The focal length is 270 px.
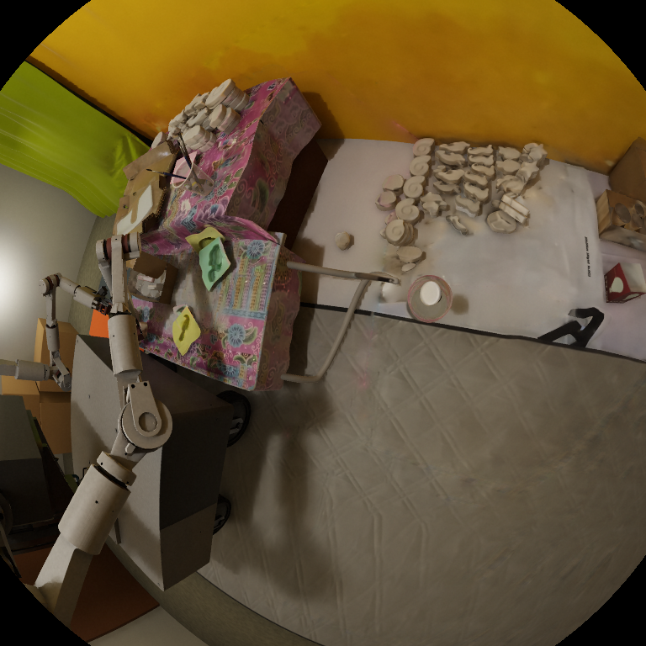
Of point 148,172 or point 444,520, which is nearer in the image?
point 444,520

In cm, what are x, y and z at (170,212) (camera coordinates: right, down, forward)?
(-40.7, -29.5, 61.1)

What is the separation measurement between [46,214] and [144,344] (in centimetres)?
181.3

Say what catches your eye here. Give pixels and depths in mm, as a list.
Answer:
- flattened cardboard box (135, 183): 697 mm
- small red white box (626, 280): 339 mm

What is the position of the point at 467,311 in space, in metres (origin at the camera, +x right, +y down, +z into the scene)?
(0.344, -0.027, 0.592)

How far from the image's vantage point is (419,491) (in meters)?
0.56

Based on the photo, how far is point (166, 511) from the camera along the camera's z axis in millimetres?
400

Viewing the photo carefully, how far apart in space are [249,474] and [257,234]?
0.69m

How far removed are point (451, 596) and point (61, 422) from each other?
2391 millimetres

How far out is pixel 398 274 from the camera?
0.67 m

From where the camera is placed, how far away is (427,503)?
548 millimetres

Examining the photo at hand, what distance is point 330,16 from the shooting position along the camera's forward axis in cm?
31.8

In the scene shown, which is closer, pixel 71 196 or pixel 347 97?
pixel 347 97

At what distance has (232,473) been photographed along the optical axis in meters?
0.76

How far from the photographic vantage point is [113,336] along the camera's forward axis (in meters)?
0.35

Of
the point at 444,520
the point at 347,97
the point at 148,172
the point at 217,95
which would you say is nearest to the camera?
the point at 217,95

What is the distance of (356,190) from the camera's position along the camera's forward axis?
0.74m

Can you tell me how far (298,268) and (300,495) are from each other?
615 millimetres
